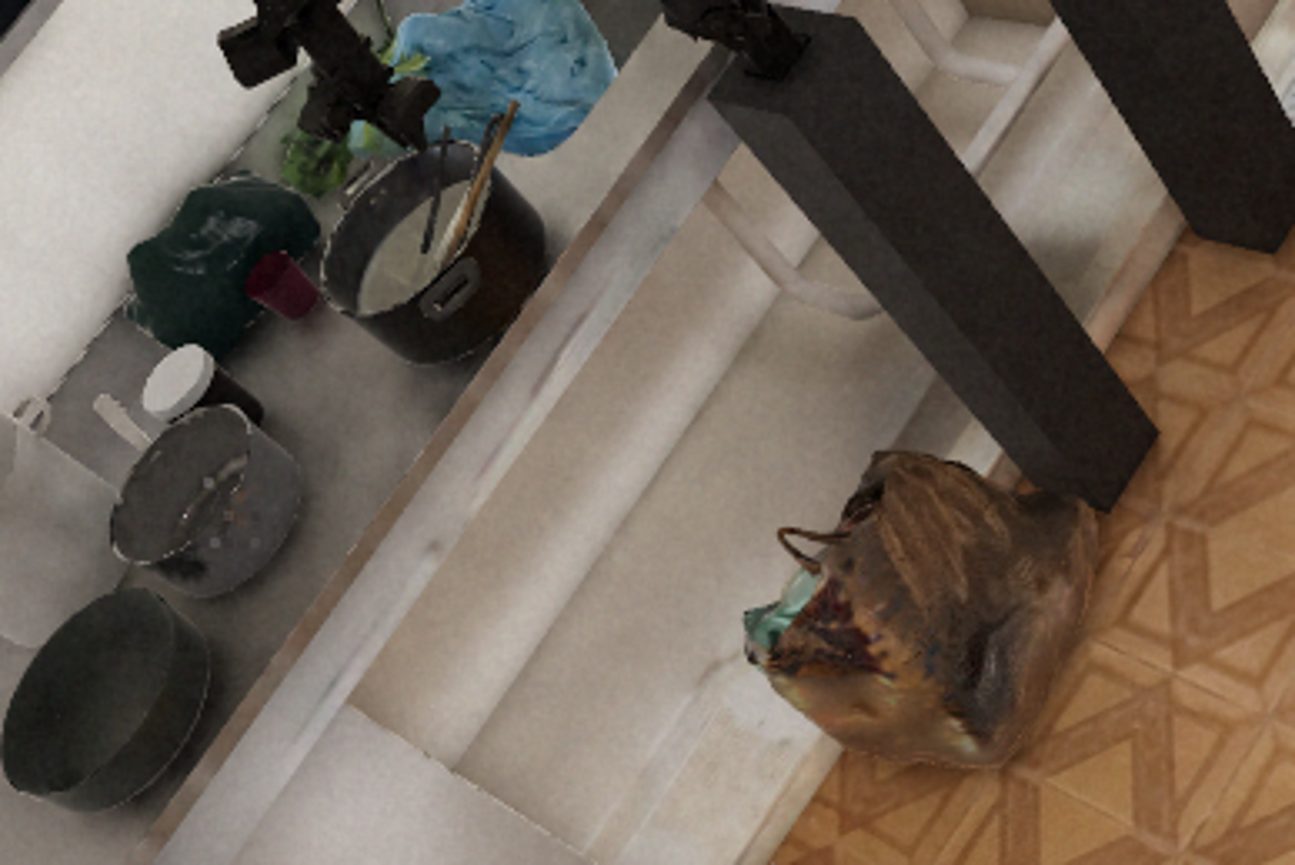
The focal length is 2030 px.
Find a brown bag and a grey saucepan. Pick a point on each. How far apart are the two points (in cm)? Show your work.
Brown bag: pixel (909, 632), depth ≈ 257.0 cm
Grey saucepan: pixel (241, 502), depth ≈ 220.9 cm
Difference across the image ≈ 75.8 cm
Depth difference = 257.0 - 220.9 = 36.1 cm
Distance = sqrt(difference across the image^2 + depth difference^2) = sqrt(75.8^2 + 36.1^2) = 84.0 cm
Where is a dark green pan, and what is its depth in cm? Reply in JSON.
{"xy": [95, 756], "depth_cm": 223.3}
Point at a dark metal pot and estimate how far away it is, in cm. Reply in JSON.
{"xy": [512, 255], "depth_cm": 223.3}
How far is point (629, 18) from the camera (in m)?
2.724
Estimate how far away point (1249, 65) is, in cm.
275.4
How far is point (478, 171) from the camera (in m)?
2.241
